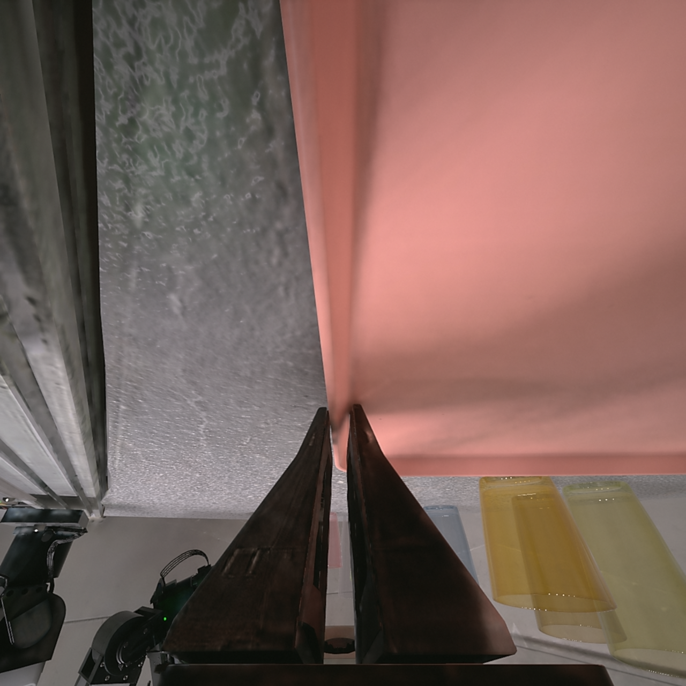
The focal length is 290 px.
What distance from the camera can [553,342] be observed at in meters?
0.08

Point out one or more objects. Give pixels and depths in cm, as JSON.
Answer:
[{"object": "short amber glass", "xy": [549, 562], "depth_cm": 21.6}]

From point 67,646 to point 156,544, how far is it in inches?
7.53

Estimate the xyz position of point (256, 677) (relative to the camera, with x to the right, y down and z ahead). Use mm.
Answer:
(-13, 50, 44)

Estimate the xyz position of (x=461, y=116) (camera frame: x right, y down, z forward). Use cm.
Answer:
(1.5, -3.0, 3.8)

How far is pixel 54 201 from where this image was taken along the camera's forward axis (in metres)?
0.06

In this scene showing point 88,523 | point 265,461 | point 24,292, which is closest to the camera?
point 24,292

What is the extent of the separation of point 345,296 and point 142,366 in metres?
0.08

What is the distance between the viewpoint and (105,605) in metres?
0.62

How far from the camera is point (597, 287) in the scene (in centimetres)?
6.5

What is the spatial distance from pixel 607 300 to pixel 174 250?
98 millimetres

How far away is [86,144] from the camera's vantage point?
66 millimetres

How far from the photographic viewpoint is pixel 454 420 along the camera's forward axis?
0.14 m

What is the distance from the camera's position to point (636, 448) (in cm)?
18.2

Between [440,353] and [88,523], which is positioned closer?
[440,353]

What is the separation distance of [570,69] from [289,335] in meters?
0.07

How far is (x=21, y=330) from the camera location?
0.280 feet

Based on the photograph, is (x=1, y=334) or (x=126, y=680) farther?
(x=126, y=680)
